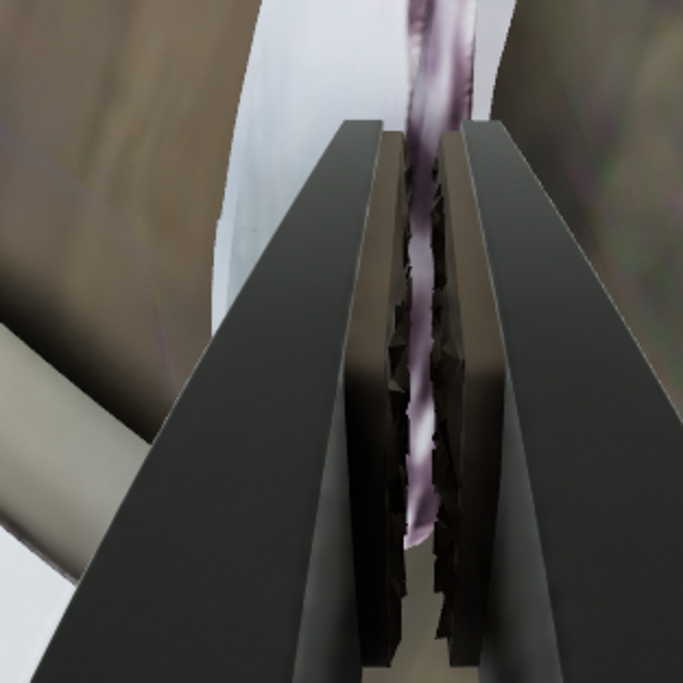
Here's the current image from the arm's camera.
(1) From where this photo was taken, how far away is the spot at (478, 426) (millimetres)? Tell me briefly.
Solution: The camera is separated from the spot at (478, 426) by 38mm.
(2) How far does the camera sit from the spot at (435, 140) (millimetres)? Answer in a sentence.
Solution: Relative to the camera, the spot at (435, 140) sits at a depth of 101mm.
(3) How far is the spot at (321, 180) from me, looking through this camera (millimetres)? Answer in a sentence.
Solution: From the viewpoint of this photo, the spot at (321, 180) is 60mm away.
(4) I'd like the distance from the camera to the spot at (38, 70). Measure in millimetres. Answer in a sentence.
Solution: From the viewpoint of this photo, the spot at (38, 70) is 222mm away.
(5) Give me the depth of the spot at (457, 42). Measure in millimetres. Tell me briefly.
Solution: The spot at (457, 42) appears at a camera distance of 100mm.
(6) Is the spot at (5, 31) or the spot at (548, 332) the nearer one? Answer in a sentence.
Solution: In this photo, of the spot at (5, 31) and the spot at (548, 332), the one closer to the camera is the spot at (548, 332).
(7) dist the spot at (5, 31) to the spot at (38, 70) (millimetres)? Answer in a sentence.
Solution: The spot at (38, 70) lies at a distance from the spot at (5, 31) of about 20mm.
